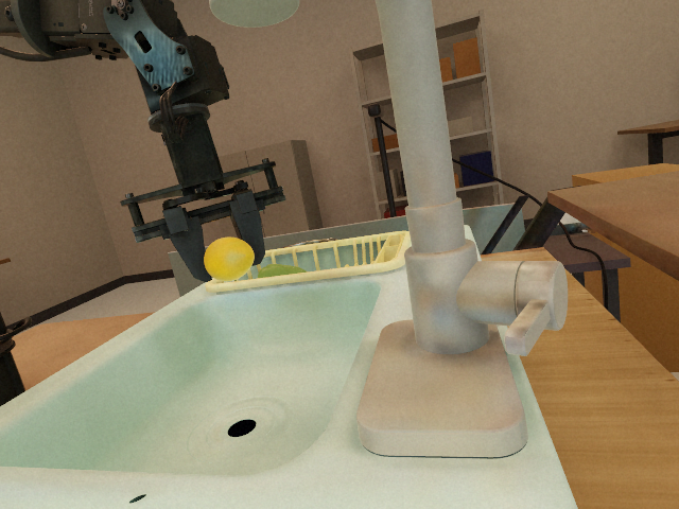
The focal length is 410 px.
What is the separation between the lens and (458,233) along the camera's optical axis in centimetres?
16.2

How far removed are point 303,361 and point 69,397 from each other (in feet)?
0.519

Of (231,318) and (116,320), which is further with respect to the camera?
(116,320)

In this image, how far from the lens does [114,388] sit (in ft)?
0.839

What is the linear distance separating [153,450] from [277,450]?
0.269ft

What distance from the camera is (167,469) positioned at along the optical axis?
228 mm

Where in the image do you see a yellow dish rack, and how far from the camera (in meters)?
(390, 253), 0.390 meters

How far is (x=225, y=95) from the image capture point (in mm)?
265

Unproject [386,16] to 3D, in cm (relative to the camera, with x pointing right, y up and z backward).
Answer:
(1.7, 8.5, -14.8)

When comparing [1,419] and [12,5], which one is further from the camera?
[12,5]

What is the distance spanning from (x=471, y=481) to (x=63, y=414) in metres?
0.218

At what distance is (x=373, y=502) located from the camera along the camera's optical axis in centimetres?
11.3

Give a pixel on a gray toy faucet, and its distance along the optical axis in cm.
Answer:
(476, 296), 15.6 cm

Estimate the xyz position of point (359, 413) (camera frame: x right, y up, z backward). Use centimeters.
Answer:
(0.6, -5.3, -13.9)

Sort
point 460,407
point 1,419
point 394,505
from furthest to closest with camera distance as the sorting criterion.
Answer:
point 1,419 > point 460,407 > point 394,505

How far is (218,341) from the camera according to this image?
35.8 cm

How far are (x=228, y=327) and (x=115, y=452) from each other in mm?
131

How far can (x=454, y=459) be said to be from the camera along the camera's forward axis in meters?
0.123

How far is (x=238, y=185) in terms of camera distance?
0.275 metres
